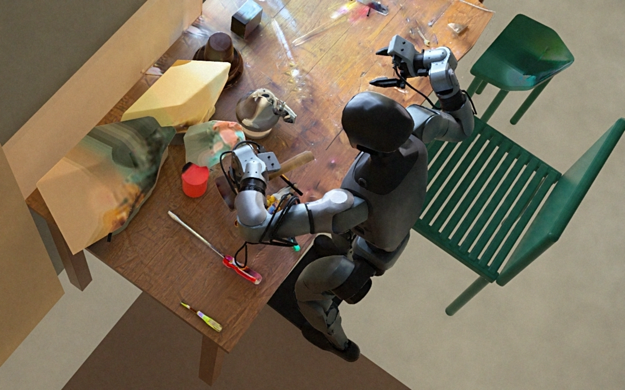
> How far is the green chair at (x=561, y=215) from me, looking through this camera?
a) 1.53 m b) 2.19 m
b
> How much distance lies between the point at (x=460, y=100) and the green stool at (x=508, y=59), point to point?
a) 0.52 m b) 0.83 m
b
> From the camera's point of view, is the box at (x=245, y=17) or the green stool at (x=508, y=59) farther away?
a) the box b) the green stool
b
